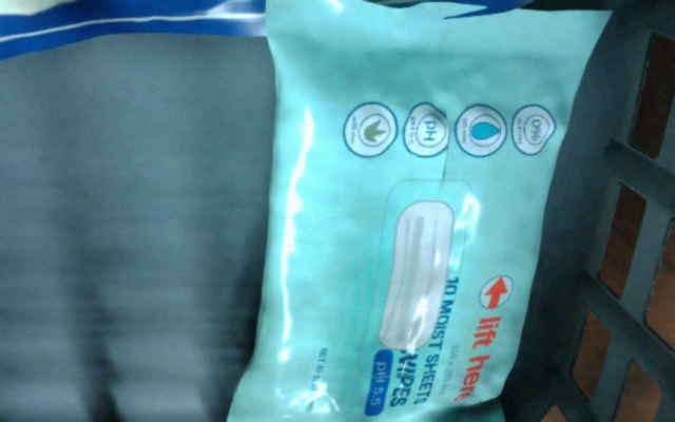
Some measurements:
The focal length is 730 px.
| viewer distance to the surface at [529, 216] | 18.0 cm. |
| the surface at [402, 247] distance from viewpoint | 17.4 cm. |
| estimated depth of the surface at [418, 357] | 18.5 cm. |
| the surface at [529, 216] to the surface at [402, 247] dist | 3.4 cm. |
